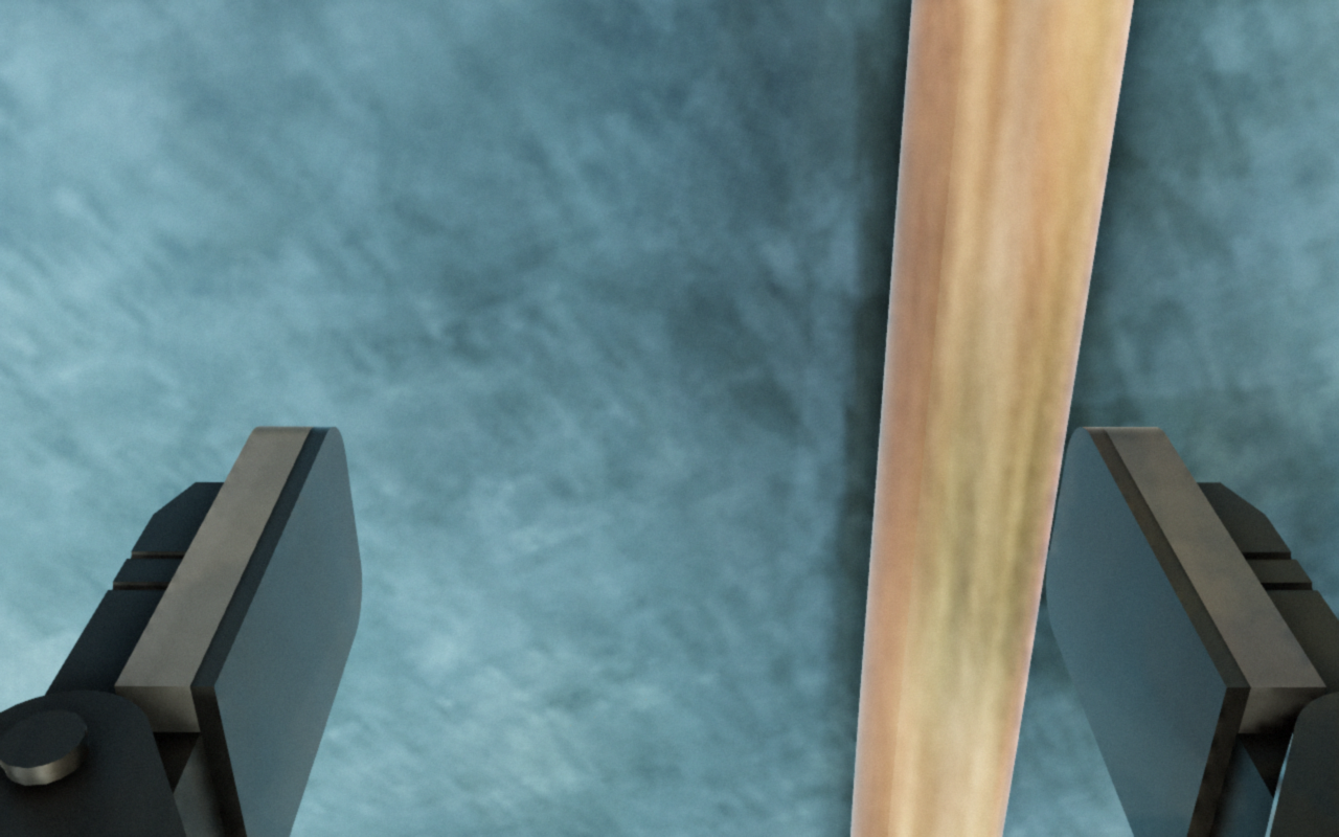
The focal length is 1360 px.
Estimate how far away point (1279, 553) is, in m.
0.109
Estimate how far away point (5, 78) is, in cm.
17.5
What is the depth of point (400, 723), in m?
0.230
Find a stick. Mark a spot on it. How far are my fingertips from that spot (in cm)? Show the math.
Where the fingertips would meet: at (705, 511), depth ≈ 12.7 cm
Stick: at (1013, 283), depth ≈ 16.3 cm
Ahead = object depth - fingertip depth = 16.3 - 12.7 = 3.6 cm
Right of the fingertips ≈ 3.8 cm
Down from the fingertips ≈ -2.5 cm
Straight-line distance = √(ahead² + right² + down²) = √(3.6² + 3.8² + (-2.5)²) = 5.8 cm
